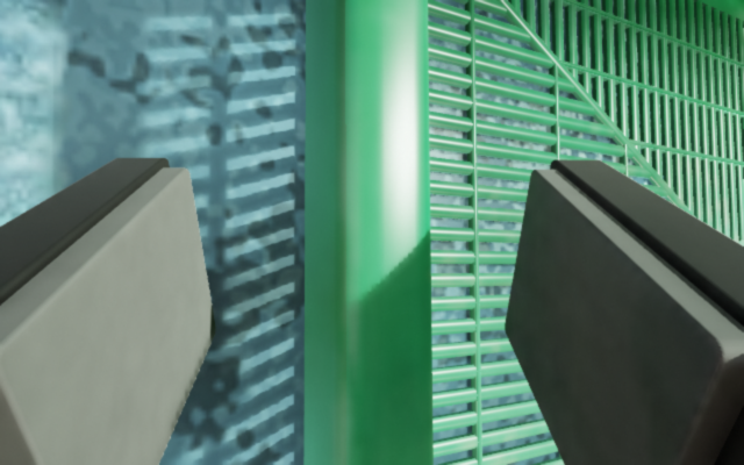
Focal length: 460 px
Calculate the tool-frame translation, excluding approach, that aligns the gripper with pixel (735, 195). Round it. To center pixel (735, 195) on the tool axis, the gripper moves 17 centimetres right and 4 centimetres down.
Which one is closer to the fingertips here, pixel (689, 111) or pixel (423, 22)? Measured against pixel (689, 111) and pixel (423, 22), the gripper tips sit closer to pixel (423, 22).
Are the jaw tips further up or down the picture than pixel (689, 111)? In the picture, the jaw tips appear further down.
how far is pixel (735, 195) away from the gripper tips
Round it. The distance from the fingertips to pixel (735, 195) is 21 centimetres.
